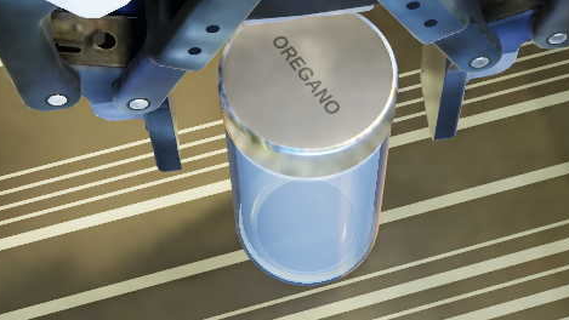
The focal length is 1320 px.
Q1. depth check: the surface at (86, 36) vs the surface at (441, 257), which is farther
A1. the surface at (441, 257)

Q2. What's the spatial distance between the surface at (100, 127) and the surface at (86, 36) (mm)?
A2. 114 millimetres

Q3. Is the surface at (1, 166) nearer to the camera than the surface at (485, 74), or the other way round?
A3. the surface at (485, 74)

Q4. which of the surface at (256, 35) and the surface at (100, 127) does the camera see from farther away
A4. the surface at (100, 127)

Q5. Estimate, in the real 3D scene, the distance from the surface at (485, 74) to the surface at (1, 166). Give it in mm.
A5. 164 millimetres

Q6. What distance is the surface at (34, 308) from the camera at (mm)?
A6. 395 millimetres

